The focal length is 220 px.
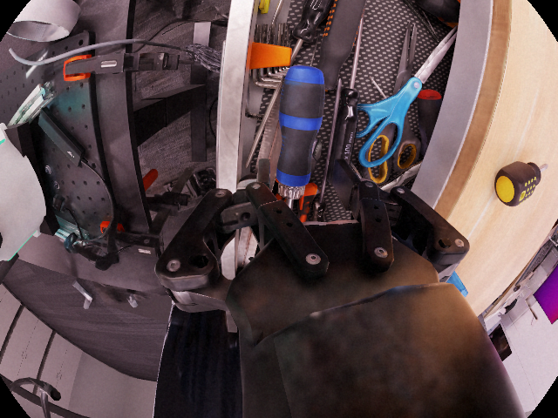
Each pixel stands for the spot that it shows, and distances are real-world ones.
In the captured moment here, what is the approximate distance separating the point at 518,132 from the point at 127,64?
0.348 m

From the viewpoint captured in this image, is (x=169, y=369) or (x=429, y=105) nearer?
(x=429, y=105)

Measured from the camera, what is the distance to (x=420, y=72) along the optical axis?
16.9cm

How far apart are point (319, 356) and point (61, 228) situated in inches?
15.92

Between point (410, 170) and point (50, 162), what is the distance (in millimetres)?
487

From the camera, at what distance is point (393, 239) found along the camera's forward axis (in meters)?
0.088

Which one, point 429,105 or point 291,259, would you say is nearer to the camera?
point 291,259

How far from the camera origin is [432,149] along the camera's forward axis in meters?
0.170

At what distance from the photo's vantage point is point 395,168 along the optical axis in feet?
0.807

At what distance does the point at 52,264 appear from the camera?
32.8 centimetres

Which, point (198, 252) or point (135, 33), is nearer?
point (198, 252)

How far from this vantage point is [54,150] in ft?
0.605

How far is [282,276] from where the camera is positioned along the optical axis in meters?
0.074

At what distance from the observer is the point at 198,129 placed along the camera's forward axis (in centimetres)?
87.5

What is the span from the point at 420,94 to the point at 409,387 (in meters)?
0.262

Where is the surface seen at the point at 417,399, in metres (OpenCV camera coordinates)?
(0.021, 0.029, 0.021)

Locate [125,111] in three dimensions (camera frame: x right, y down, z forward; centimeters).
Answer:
(-17.0, -10.9, 19.2)
